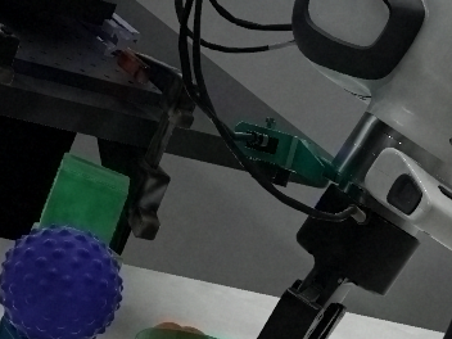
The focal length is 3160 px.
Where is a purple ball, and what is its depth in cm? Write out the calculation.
Location: (55, 272)
Edge pixels: (1, 266), (119, 308)
Span in pixels = √((119 − 1)² + (308 − 266)²) = 125 px
True span ≈ 8.6 cm
Distance = focal length × true span ÷ span in pixels = 3160 × 8.6 ÷ 125 = 217.4 cm
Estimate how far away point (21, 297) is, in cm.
214.2
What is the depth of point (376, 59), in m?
2.136
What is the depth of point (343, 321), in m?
2.752
